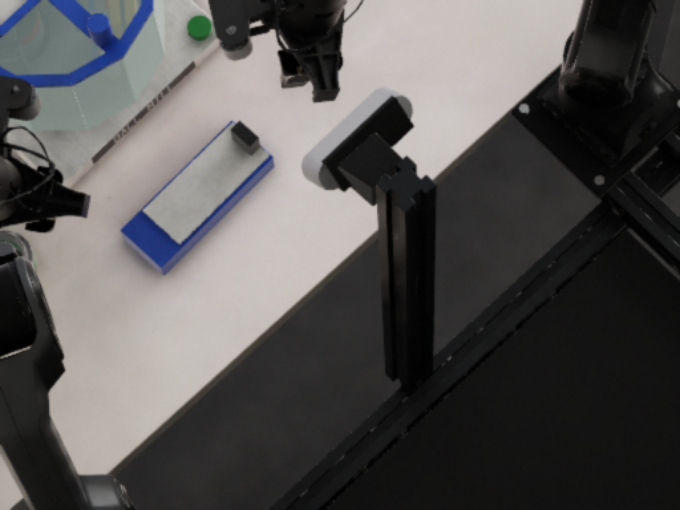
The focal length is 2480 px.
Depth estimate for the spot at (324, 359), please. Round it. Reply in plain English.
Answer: 2.9 meters from the camera.
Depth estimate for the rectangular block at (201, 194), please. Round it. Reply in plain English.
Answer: 2.2 meters from the camera.
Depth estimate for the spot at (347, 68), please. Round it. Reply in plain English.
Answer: 2.3 meters from the camera.
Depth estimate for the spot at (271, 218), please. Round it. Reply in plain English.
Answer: 2.2 meters from the camera.
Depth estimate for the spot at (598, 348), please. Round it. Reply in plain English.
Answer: 2.2 meters from the camera.
